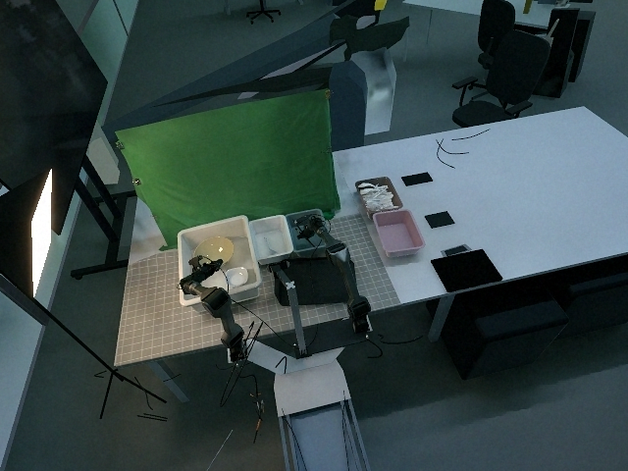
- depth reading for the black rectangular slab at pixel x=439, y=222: 2.27 m.
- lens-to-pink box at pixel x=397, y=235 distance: 2.22 m.
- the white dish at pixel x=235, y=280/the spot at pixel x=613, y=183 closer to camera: The white dish at pixel x=235, y=280.
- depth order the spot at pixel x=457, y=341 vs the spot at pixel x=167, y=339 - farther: The spot at pixel x=457, y=341.
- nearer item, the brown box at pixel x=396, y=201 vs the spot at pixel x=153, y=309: The spot at pixel x=153, y=309.
